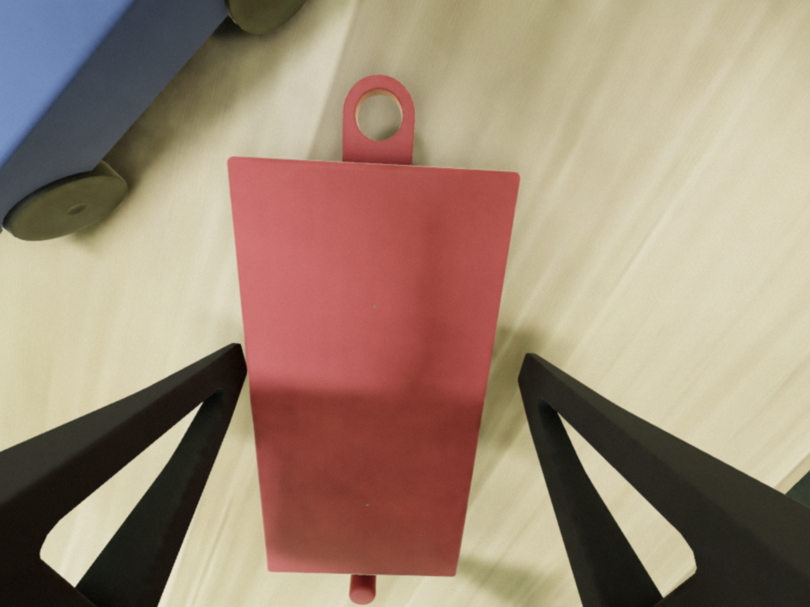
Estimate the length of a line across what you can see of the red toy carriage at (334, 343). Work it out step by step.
True span: about 7.2 cm
Edge pixels: (245, 352), (496, 327)
Span in pixels = sqrt((496 - 245)^2 + (352 - 327)^2) = 252 px
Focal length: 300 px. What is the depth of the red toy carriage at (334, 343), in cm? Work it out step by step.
Depth = focal length * true span / span in pixels = 300 * 7.2 / 252 = 8.6 cm
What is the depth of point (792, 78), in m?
0.11
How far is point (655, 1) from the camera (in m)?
0.10
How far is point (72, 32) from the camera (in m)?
0.07
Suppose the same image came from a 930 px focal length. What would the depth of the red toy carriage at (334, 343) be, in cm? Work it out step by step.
Depth = focal length * true span / span in pixels = 930 * 7.2 / 252 = 26.6 cm
